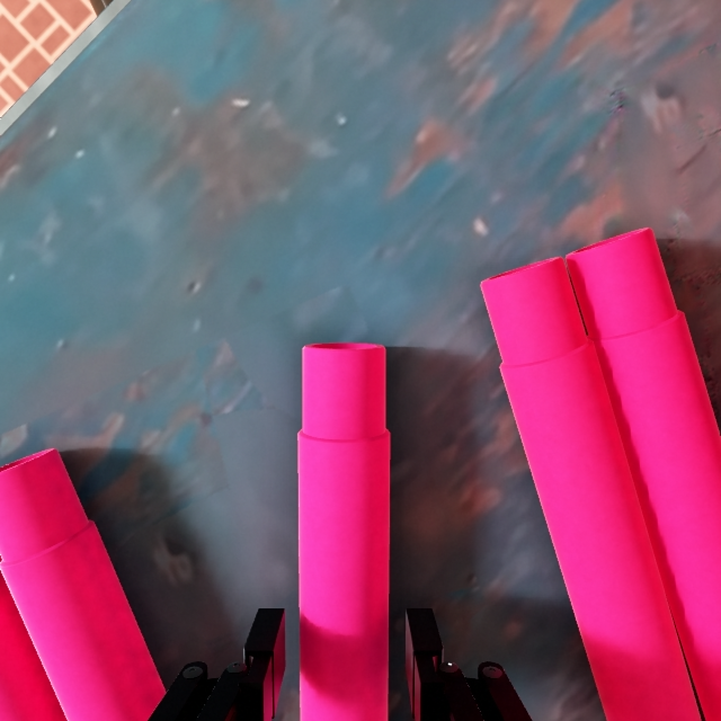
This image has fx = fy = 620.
**Question:** distance from camera to the pink tube leg at (332, 541)? Reply in plain English.
**Answer:** The distance from the camera to the pink tube leg at (332, 541) is 16.3 cm.

**Question:** How much distance separates the camera from point (667, 586)? Reply in plain English.
**Answer:** From the look of it, point (667, 586) is 17.7 cm from the camera.

**Question:** What distance is point (701, 599) from the camera at? Reply in plain English.
**Answer:** From where the picture was taken, point (701, 599) is about 16.8 cm away.

**Question:** Tell me the distance from the viewpoint to point (679, 404). Reply in plain English.
**Answer:** The estimated depth of point (679, 404) from the camera is 15.9 cm.

**Question:** Tell me the distance from the camera to point (374, 459). Reply in plain English.
**Answer:** The distance between the lens and point (374, 459) is 16.3 cm.

**Question:** I'm wondering how far point (339, 642) is from point (679, 404). Reply in plain English.
**Answer:** Point (339, 642) lies at a distance from point (679, 404) of about 10.9 cm.

**Question:** Tell me the distance from the viewpoint to point (339, 642). Reply in plain English.
**Answer:** Measured from the camera, point (339, 642) is 16.6 cm away.

**Question:** Straight-line distance, point (384, 610) to the pink tube leg at (332, 541)? Reply in plain English.
**Answer:** Point (384, 610) and the pink tube leg at (332, 541) are 2.8 cm apart.

